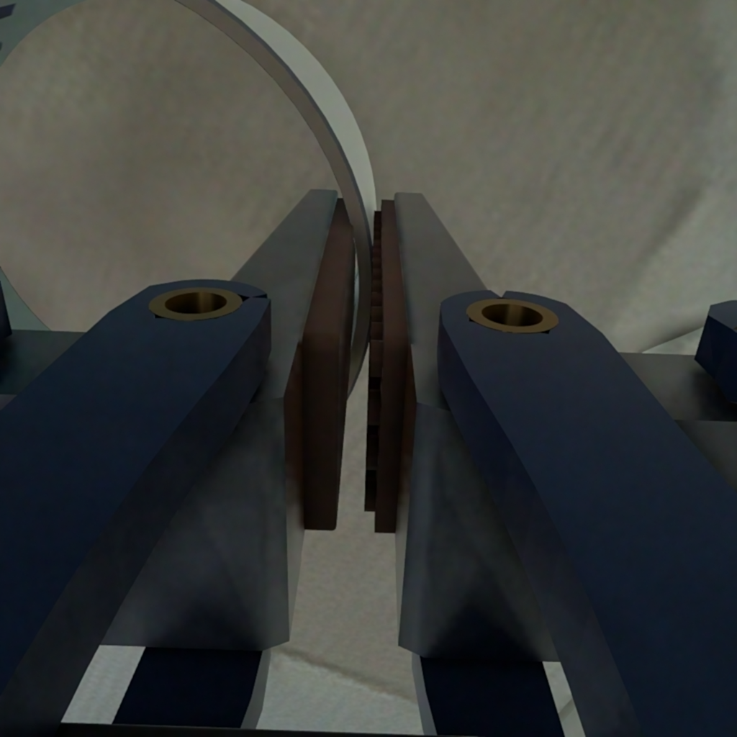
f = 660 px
### how far pixel <6, 39> from pixel <422, 282>
[metres]
About 0.095 meters

### how far pixel <490, 353> from pixel <467, 281>
[metres]
About 0.027 meters

### how far pixel <453, 443> from pixel <282, 52>
[metres]
About 0.062 meters

### checking depth order, pixel <282, 52> or pixel <490, 353> nearer the camera?
Pixel <490, 353>

### Give me the range from the camera to pixel <6, 39>. [metres]
About 0.111 meters

### Which of these is closer to the viewer: pixel <467, 281> or pixel <453, 443>?
Pixel <453, 443>

